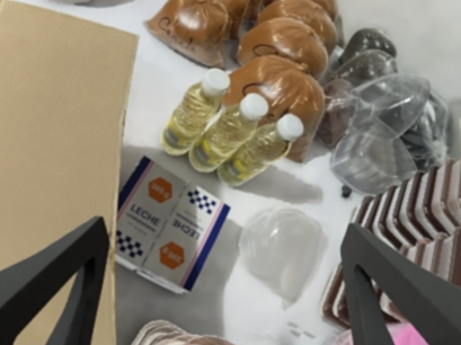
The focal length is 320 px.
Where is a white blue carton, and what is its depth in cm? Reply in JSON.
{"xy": [196, 233], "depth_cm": 36.5}
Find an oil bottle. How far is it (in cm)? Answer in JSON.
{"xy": [215, 135], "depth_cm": 40.4}
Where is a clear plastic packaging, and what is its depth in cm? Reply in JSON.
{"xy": [409, 123], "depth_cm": 56.2}
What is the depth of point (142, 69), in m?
0.514
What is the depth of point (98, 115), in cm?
23.3
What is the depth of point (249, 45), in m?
0.556
